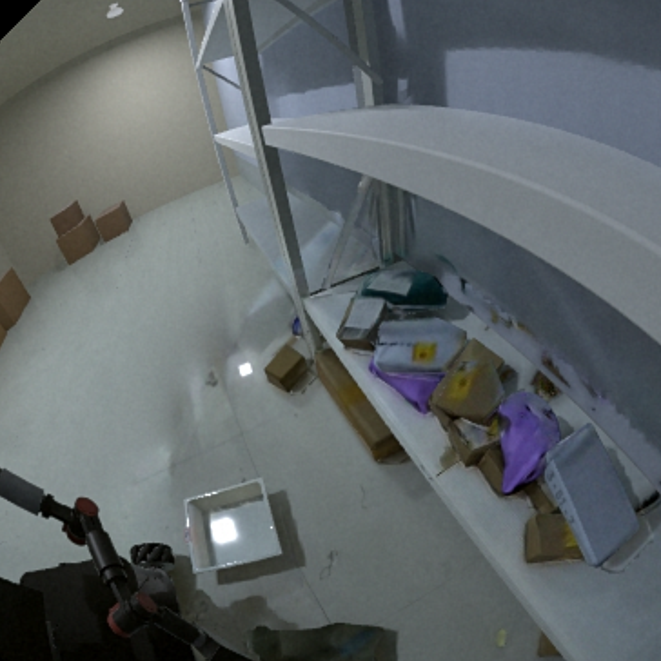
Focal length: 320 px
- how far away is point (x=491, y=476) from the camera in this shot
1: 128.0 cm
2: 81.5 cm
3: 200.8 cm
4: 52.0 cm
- 4
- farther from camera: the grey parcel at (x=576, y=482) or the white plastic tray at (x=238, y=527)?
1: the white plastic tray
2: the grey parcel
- 1
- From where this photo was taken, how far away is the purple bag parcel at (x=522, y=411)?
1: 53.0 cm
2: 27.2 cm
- 1
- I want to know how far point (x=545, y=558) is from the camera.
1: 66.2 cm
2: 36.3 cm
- 2
